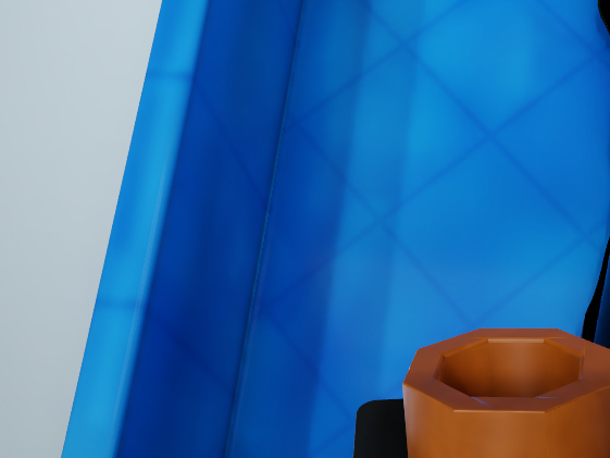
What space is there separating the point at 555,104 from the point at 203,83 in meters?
0.099

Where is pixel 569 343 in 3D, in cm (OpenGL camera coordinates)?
(3.8, -1.6, -16.5)

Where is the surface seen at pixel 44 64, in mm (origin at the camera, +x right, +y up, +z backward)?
(-71, 45, -324)

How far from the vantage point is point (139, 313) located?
213mm

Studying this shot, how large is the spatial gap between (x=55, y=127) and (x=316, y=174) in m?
0.074

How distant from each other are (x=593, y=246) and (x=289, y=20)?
0.317ft

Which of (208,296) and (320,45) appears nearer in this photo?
(208,296)

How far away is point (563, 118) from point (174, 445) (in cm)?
12.7

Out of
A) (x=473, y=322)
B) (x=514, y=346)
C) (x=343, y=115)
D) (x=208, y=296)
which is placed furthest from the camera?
(x=343, y=115)

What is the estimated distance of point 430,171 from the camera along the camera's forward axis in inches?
11.37

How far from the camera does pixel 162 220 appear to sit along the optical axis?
8.67 inches

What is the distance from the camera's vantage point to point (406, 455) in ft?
0.534

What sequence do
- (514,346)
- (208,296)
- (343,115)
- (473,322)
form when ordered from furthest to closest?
(343,115) → (473,322) → (208,296) → (514,346)

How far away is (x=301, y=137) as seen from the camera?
29.8 centimetres

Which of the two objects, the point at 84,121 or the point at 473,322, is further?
the point at 84,121

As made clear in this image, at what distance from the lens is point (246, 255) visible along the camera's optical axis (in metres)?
0.276

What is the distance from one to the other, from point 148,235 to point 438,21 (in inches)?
4.75

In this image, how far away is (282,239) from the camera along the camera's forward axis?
28.8cm

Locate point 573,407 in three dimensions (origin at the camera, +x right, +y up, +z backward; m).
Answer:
(0.034, -0.023, -0.148)

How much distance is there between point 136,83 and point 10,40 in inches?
1.59

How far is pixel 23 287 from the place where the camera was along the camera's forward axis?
30.0 centimetres

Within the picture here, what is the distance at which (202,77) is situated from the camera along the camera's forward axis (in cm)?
23.6
